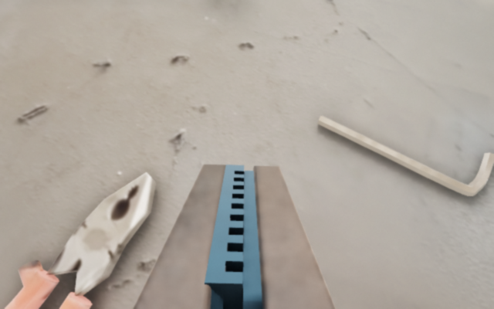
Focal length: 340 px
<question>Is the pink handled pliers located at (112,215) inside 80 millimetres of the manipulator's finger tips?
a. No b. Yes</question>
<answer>a</answer>
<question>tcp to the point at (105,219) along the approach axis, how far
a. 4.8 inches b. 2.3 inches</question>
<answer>a</answer>
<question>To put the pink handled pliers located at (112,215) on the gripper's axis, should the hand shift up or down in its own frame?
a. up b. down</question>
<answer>b</answer>
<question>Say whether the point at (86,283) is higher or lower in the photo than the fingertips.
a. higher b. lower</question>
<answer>b</answer>
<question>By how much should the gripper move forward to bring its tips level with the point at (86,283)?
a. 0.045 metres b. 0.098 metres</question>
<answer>b</answer>
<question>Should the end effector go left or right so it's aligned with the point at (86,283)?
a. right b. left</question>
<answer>b</answer>
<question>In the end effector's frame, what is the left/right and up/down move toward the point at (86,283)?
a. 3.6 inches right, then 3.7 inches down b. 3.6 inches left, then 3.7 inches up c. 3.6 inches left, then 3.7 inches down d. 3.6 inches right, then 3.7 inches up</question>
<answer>c</answer>
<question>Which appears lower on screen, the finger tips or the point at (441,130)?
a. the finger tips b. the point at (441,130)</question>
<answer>a</answer>
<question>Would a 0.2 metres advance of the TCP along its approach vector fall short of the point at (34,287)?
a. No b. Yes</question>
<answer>a</answer>
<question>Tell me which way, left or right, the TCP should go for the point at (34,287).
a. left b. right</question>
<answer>a</answer>
